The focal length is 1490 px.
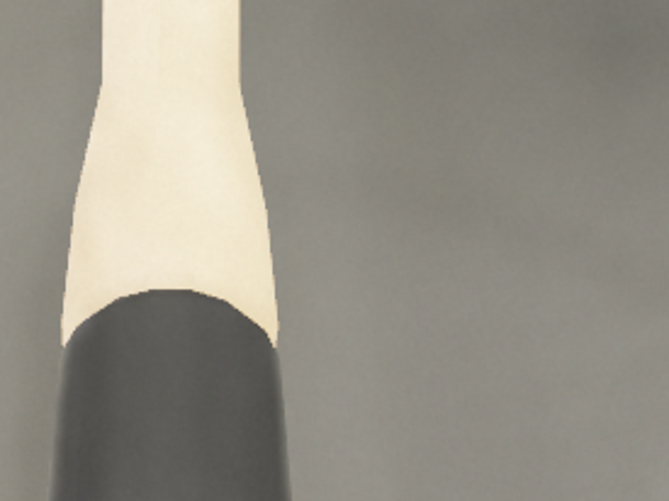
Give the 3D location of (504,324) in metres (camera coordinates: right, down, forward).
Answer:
(0.025, 0.011, 0.225)

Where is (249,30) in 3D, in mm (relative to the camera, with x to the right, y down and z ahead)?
(-15, -37, 257)

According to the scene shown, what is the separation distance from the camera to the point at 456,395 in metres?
0.22

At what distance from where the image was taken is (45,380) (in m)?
0.21

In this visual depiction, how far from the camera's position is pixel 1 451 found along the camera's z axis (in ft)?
0.68

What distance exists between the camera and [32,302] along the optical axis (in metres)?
0.22

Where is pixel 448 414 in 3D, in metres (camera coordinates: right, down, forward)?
(0.016, 0.024, 0.216)

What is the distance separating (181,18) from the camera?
149 millimetres

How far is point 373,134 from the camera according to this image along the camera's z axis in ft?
0.80

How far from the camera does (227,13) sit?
0.15 m

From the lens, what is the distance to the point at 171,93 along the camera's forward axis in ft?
0.46

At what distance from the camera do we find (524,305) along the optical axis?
228mm
